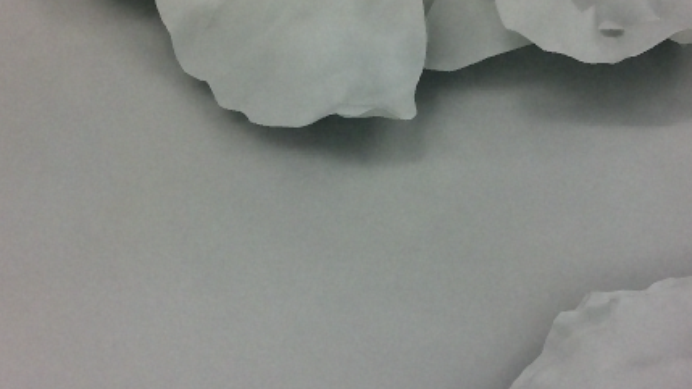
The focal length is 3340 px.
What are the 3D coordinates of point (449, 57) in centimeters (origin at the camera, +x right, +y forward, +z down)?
(2.0, 65.6, -2.7)

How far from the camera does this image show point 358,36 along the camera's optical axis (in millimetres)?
648

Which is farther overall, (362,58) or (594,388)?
(362,58)

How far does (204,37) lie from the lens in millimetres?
661

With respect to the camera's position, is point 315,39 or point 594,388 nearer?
point 594,388

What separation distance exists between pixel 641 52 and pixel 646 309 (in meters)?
0.051

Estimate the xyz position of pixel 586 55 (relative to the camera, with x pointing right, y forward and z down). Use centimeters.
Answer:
(4.6, 63.9, -2.7)

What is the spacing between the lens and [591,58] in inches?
25.14

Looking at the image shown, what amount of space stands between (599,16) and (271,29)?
0.210 ft

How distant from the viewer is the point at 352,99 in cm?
64.7

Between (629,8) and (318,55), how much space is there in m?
0.061

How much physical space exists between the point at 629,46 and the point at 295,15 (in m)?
0.066

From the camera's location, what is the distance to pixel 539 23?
2.091 feet

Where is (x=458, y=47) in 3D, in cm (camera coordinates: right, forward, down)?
(2.2, 65.5, -2.9)

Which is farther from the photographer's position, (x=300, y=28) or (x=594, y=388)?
(x=300, y=28)

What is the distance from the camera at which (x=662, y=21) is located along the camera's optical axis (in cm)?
64.0

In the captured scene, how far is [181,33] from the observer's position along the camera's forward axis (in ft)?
2.168

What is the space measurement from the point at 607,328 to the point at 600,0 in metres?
0.077

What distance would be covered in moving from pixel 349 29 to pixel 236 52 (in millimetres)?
24

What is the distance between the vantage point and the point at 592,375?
60.6 cm

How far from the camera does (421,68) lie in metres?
0.647
